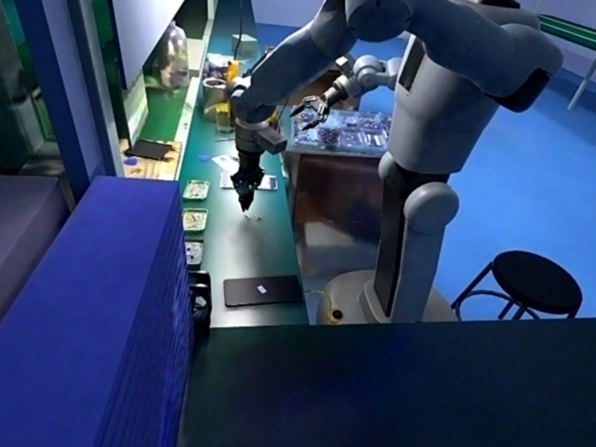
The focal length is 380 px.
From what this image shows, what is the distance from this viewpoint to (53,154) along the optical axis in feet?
3.60

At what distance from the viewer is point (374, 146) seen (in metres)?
1.48

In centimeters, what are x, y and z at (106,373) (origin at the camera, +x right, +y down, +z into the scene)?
(-14.5, 11.5, 28.6)

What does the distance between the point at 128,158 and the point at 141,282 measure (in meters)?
0.87

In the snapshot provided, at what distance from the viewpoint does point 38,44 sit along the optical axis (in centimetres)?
39.3

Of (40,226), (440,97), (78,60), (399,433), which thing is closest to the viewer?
(40,226)

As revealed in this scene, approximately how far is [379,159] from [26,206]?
132.6 centimetres

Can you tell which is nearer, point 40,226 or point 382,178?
point 40,226

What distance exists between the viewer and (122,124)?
1399 millimetres

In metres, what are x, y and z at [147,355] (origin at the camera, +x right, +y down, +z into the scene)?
(-0.147, 0.130, 0.370)

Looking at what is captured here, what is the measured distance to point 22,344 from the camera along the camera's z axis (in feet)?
0.98

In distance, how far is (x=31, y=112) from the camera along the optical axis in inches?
42.49

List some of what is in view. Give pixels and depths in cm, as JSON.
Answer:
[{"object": "stool", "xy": [532, 285], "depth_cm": 137.5}, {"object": "black rectangular slab", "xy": [249, 297], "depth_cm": 79.3}, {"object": "bottle", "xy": [174, 43], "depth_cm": 163.1}]

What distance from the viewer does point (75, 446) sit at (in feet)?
0.80

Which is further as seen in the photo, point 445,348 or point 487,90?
point 445,348

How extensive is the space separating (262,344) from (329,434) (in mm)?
201

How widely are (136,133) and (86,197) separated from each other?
244mm

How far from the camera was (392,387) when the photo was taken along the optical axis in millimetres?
672
